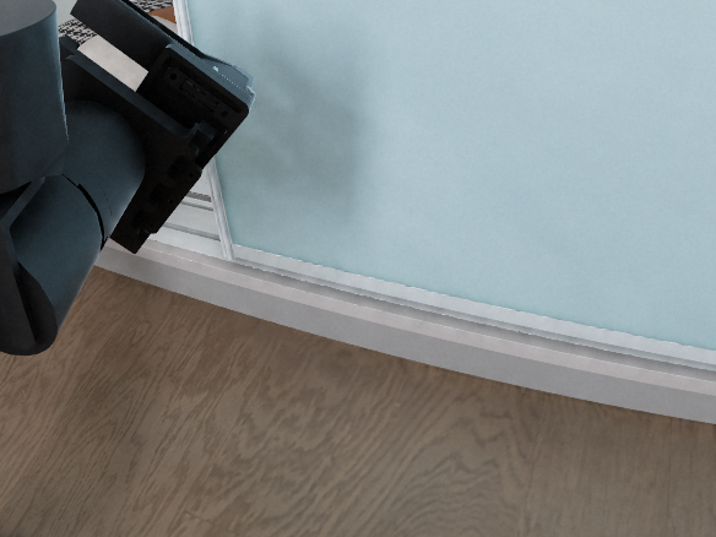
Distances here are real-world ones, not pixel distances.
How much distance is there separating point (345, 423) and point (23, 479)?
304 mm

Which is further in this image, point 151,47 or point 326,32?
point 326,32

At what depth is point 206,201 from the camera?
637 mm

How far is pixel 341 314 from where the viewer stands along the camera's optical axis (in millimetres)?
538

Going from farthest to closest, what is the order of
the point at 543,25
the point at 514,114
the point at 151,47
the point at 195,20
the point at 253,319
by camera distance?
the point at 253,319
the point at 195,20
the point at 514,114
the point at 543,25
the point at 151,47

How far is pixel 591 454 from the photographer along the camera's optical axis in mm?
458

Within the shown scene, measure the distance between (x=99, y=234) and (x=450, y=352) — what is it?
372 millimetres

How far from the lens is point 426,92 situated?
1.199 ft

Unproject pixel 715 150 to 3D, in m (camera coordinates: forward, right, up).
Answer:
(0.313, 0.229, 0.071)

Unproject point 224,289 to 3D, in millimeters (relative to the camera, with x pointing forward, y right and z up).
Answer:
(581, -137, -23)

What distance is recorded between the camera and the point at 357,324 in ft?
1.768

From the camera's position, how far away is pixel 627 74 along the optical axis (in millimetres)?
306

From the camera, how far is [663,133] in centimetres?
32.1

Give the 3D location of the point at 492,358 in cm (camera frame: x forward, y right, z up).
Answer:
(50.5, 12.0, -8.2)

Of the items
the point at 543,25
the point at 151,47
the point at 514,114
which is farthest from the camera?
the point at 514,114

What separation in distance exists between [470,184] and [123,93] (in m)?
0.251

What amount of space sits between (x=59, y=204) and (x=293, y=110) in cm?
25.3

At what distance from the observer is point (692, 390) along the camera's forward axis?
44.3 centimetres

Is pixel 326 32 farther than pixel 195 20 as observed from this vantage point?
No

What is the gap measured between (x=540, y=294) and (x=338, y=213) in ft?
0.575

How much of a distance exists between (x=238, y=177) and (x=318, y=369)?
0.196 metres

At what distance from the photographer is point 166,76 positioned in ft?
0.799

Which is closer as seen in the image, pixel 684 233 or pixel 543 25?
pixel 543 25
